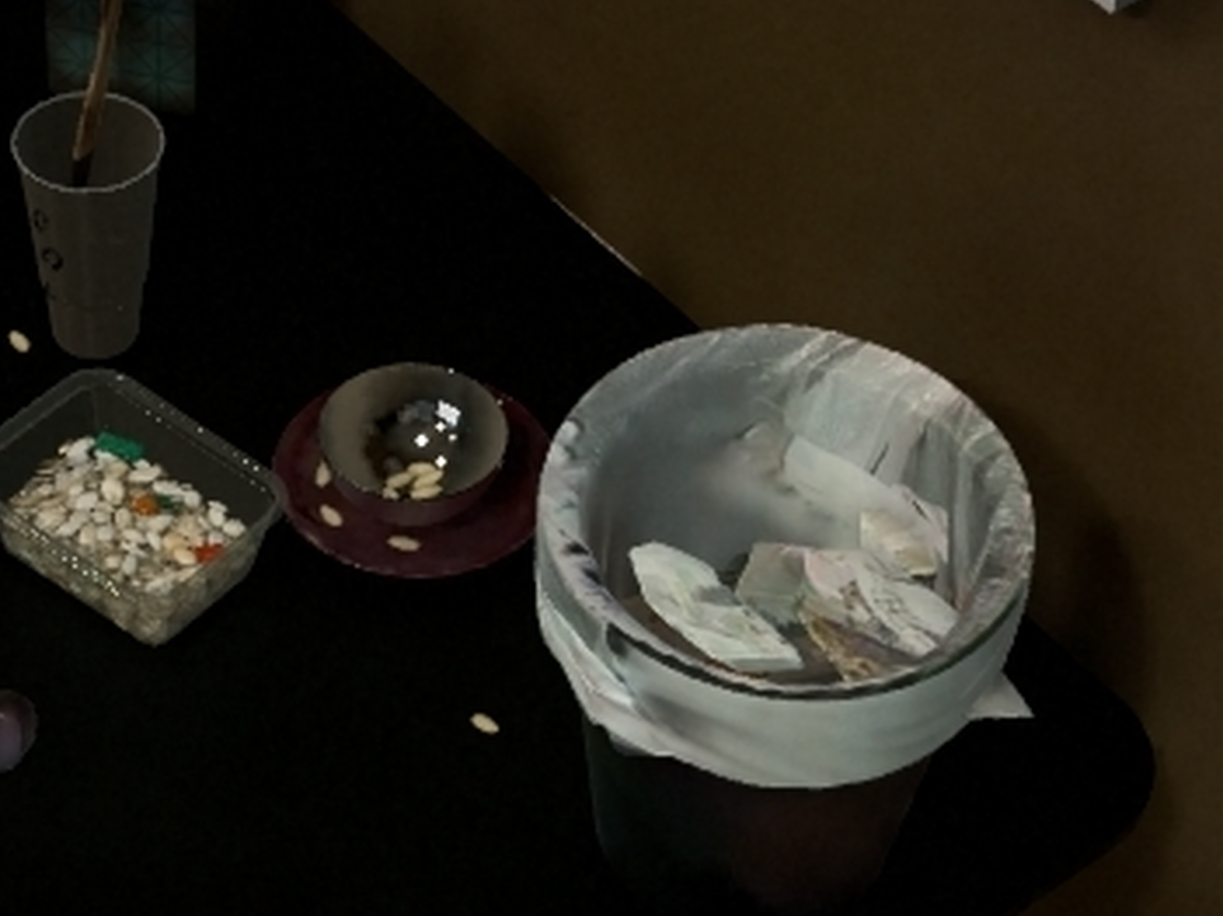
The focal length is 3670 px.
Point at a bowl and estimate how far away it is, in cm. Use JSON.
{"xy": [374, 440], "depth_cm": 242.3}
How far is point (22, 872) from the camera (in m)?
2.17
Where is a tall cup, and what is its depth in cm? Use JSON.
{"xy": [92, 322], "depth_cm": 244.7}
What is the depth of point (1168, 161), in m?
2.09
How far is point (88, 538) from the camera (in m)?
2.31
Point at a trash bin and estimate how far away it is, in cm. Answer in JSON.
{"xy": [743, 430], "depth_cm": 217.1}
